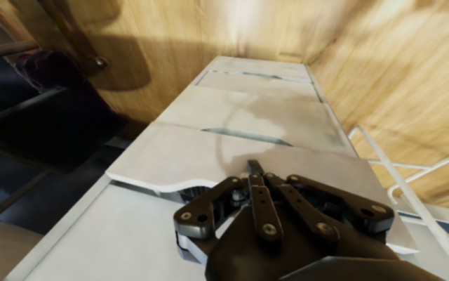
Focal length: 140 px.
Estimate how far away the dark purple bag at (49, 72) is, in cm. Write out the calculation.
Physical size ≈ 19.8 cm
Opposite edges: (49, 50), (49, 89)
Apparent size = 89 − 50 = 39 px
Depth = focal length × physical size ÷ apparent size = 140 × 19.8 ÷ 39 = 71.1 cm
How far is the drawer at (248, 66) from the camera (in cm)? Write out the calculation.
Physical size ≈ 32.2 cm
Opposite edges: (214, 63), (307, 73)
Apparent size = √((307 − 214)² + (73 − 63)²) = 94 px
Depth = focal length × physical size ÷ apparent size = 140 × 32.2 ÷ 94 = 48.0 cm
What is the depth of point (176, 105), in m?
0.283
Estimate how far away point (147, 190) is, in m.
0.263
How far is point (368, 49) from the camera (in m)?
0.471
